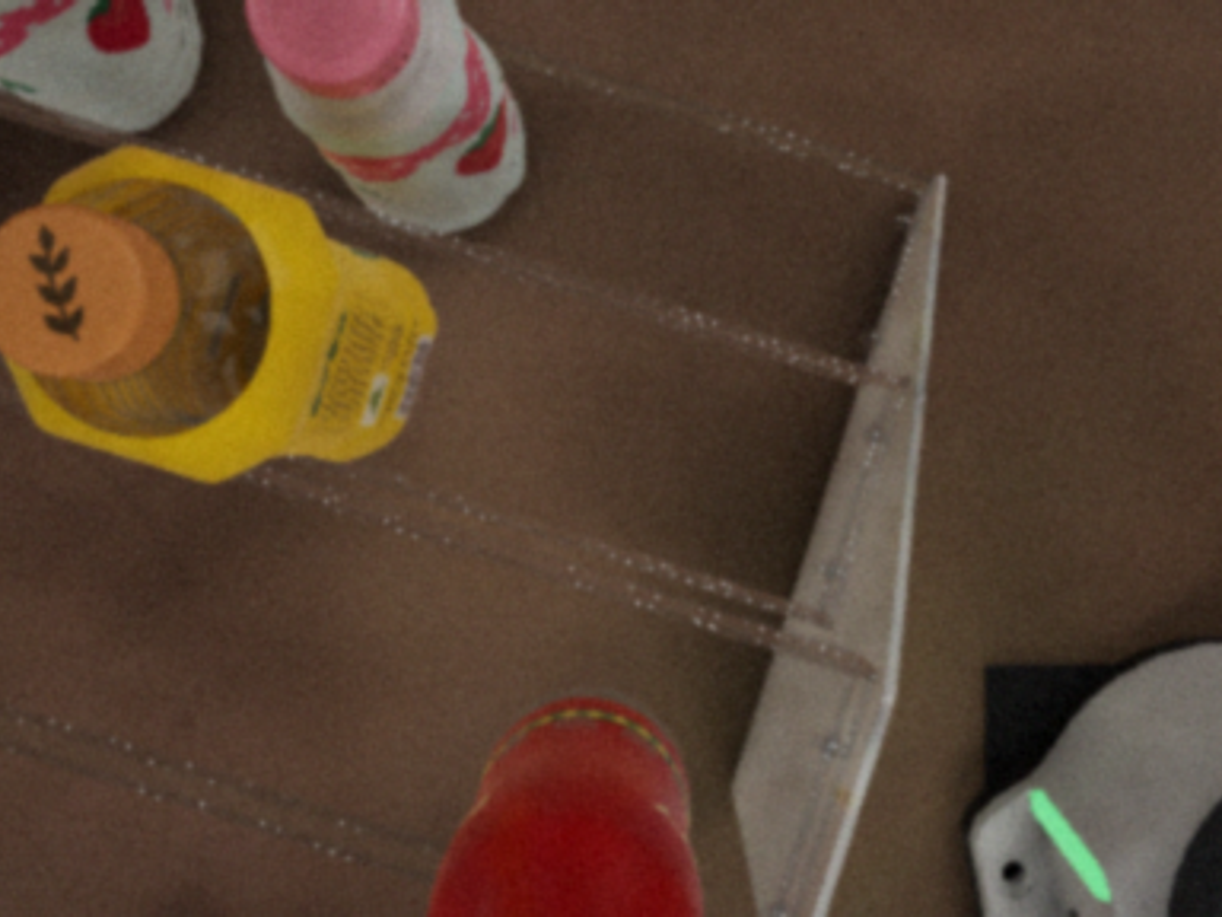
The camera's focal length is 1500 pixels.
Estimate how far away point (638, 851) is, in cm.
25.5
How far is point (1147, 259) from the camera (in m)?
0.560
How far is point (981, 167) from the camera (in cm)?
56.0
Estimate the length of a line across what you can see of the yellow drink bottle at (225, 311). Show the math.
Real span ≈ 6.1 cm
Edges: (175, 473), (265, 184)
Apparent span = sqrt((265 - 175)^2 + (473 - 184)^2) = 303 px
